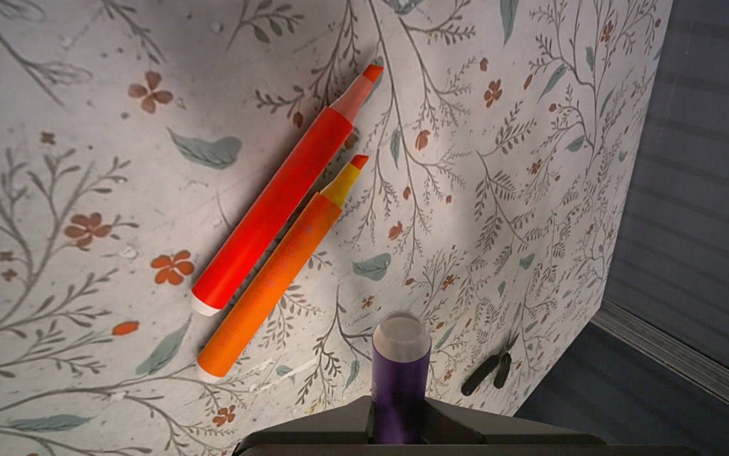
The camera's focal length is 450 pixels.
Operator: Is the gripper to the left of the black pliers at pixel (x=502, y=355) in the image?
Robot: yes
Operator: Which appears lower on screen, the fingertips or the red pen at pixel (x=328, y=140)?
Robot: the fingertips
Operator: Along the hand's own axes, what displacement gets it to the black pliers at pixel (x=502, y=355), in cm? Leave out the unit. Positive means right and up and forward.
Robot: [14.4, -11.0, 35.0]
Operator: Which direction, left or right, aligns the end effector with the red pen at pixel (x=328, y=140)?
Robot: left
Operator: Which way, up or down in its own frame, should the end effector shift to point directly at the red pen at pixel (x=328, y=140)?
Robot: up
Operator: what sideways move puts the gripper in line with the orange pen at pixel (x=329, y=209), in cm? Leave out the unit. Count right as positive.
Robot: -2.5
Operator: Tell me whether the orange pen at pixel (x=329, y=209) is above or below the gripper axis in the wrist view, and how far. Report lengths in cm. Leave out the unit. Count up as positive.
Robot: 6.3
